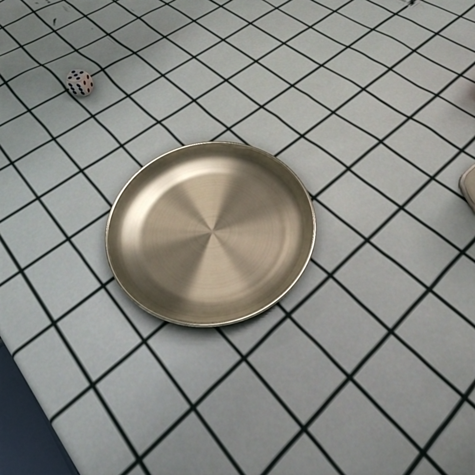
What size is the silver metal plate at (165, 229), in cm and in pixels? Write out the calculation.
True size ≈ 13.7 cm
Edge pixels: (109, 267), (311, 200)
Size in pixels = √((311 - 109)² + (267 - 200)²) = 213 px
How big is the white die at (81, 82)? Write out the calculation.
True size ≈ 2.2 cm
Edge pixels: (66, 82), (92, 82)
Size in pixels = 92 - 66 = 26 px
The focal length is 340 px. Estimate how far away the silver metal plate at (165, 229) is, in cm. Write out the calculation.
Depth = focal length × true size / size in pixels = 340 × 13.7 / 213 = 21.9 cm
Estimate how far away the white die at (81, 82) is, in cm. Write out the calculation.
Depth = focal length × true size / size in pixels = 340 × 2.2 / 26 = 28.8 cm
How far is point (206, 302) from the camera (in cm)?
20.6
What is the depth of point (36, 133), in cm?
28.5
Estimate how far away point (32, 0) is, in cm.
37.8
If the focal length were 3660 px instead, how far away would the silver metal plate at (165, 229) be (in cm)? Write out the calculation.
Depth = focal length × true size / size in pixels = 3660 × 13.7 / 213 = 235.4 cm
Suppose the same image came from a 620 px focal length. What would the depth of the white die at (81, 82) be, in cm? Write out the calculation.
Depth = focal length × true size / size in pixels = 620 × 2.2 / 26 = 52.5 cm
